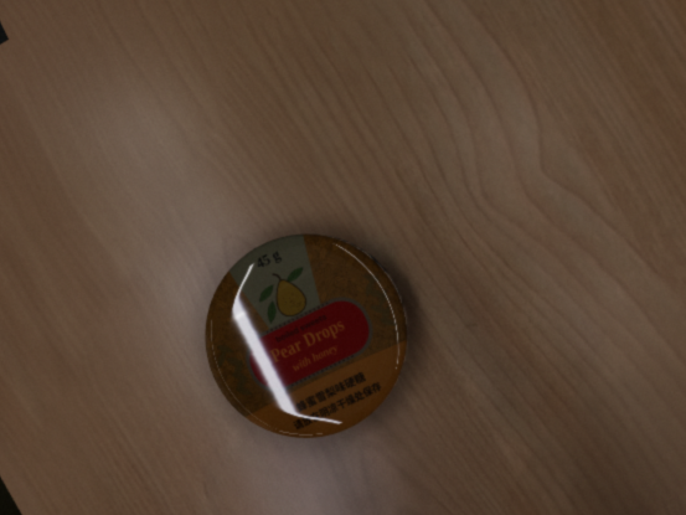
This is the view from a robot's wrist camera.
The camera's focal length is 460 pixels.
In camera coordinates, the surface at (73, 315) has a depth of nineteen centimetres.
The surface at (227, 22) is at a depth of nineteen centimetres.
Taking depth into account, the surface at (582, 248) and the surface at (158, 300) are seventeen centimetres apart.
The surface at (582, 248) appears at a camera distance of seventeen centimetres.
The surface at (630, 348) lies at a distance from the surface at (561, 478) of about six centimetres.
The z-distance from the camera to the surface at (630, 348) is seventeen centimetres.
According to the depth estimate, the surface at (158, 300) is eighteen centimetres from the camera.
